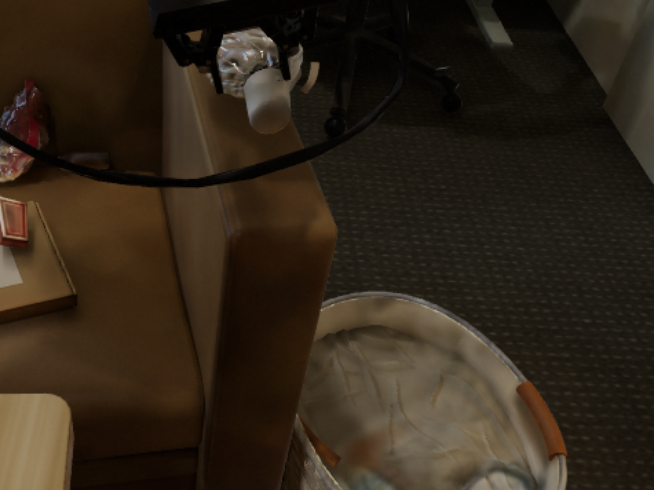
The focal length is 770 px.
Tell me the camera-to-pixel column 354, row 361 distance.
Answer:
112.6 cm.
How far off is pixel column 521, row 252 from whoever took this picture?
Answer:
183.9 cm.
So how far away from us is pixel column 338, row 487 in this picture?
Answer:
89.7 cm.
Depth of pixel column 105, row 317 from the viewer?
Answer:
86.9 cm.
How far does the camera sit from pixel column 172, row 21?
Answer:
53.5 cm.
